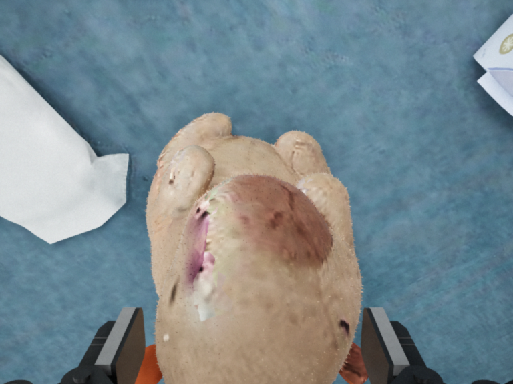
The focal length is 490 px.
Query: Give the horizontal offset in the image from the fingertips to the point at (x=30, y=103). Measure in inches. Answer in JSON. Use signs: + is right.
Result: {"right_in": -6.3}
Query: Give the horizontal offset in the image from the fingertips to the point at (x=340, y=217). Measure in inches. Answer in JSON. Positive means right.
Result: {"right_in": 1.8}
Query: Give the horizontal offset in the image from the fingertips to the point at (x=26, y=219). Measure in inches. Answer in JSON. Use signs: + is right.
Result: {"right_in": -7.2}
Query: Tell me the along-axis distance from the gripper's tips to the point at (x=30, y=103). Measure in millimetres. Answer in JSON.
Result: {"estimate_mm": 177}
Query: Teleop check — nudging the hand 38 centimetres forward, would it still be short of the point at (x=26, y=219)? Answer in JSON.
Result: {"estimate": false}
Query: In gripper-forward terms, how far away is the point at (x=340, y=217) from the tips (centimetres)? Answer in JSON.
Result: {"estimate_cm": 6.6}
